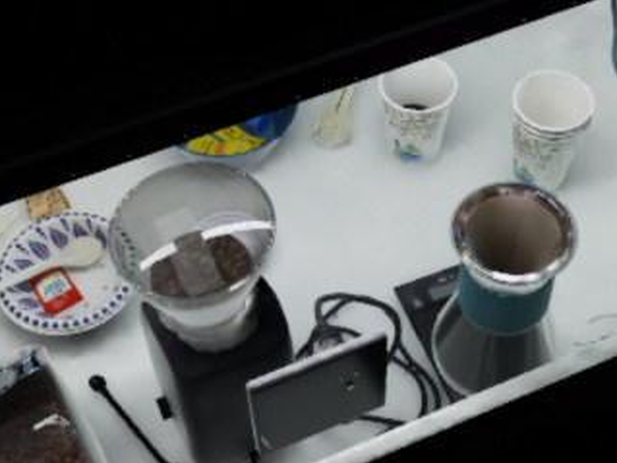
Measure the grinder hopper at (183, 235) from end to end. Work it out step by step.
Real size ≈ 13.6 cm
Opposite edges: (118, 269), (268, 193)
Size in the image = sqrt((268 - 118)^2 + (269 - 193)^2) = 168 px
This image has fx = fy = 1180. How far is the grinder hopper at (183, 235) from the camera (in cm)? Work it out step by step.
Distance = focal length * real size / size in the image = 1180 * 13.6 / 168 = 95.5 cm
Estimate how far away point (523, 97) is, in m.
1.329
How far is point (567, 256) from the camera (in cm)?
103.9
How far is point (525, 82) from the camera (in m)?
1.313
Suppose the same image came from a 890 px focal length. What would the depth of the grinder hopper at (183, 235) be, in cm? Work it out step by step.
Distance = focal length * real size / size in the image = 890 * 13.6 / 168 = 72.0 cm
